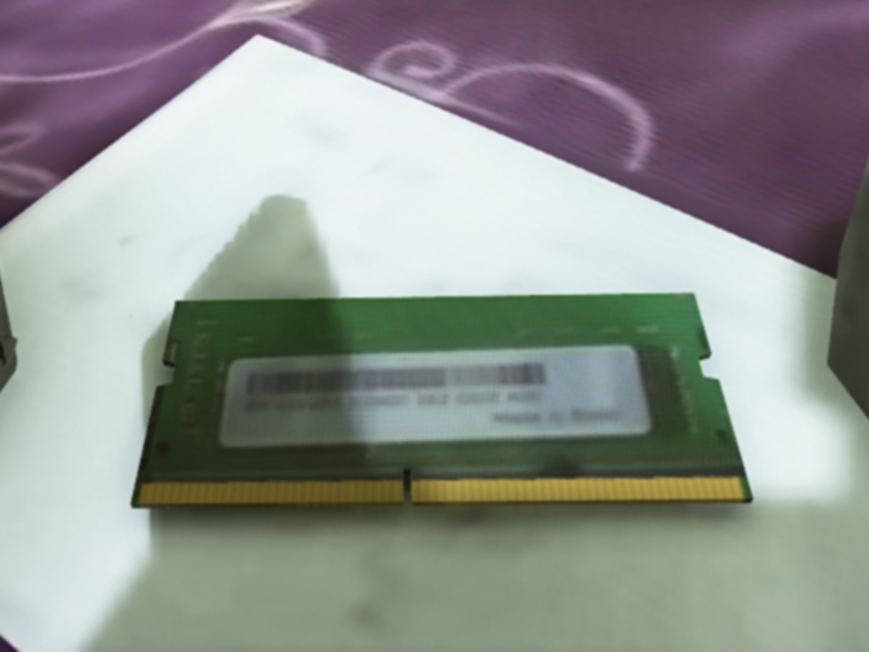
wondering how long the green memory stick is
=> Looks like 6.9 centimetres.
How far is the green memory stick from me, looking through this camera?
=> Around 11.3 centimetres.
